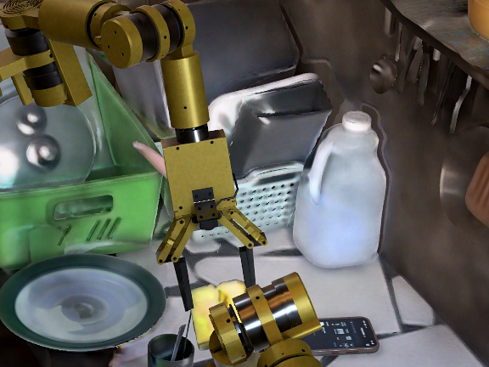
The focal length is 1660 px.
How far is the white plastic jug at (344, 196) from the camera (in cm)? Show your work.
True span ≈ 13.9 cm
Edges: (298, 190), (383, 201)
Span in the image = √((383 - 298)² + (201 - 190)²) = 86 px
Distance from the camera = focal length · true span / span in the image = 1660 · 13.9 / 86 = 268.3 cm
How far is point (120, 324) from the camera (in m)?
2.488
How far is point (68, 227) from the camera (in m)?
2.721
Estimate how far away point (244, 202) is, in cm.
267.4
